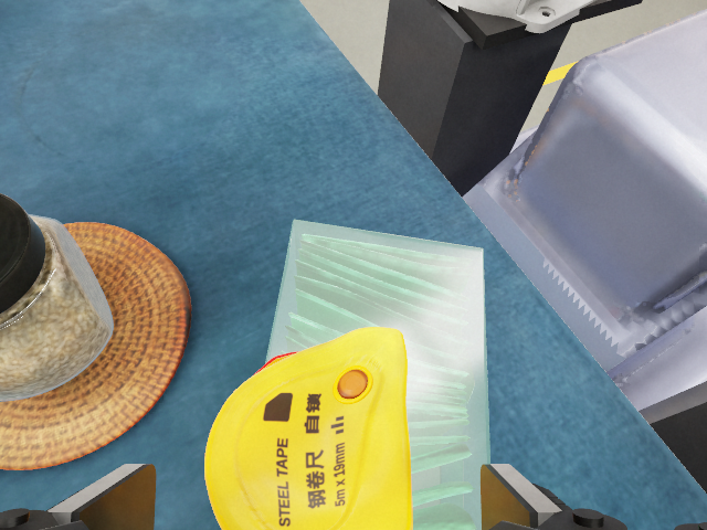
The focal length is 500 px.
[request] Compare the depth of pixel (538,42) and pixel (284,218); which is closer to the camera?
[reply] I'd say pixel (284,218).
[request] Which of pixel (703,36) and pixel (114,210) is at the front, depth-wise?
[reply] Pixel (114,210) is nearer.
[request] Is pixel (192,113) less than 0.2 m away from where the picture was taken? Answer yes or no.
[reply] no
